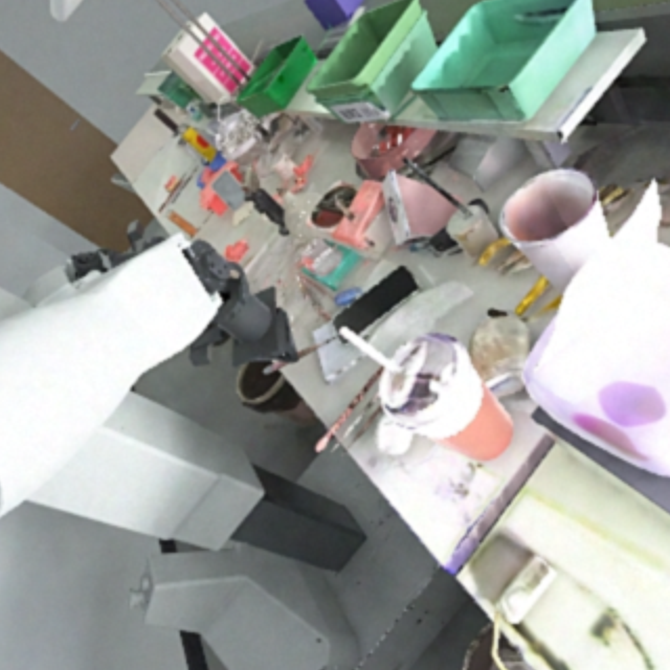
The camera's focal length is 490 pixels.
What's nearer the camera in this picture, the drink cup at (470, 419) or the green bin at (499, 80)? The drink cup.
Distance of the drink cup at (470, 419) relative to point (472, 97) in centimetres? About 36 cm.
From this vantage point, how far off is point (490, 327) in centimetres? About 58 cm.
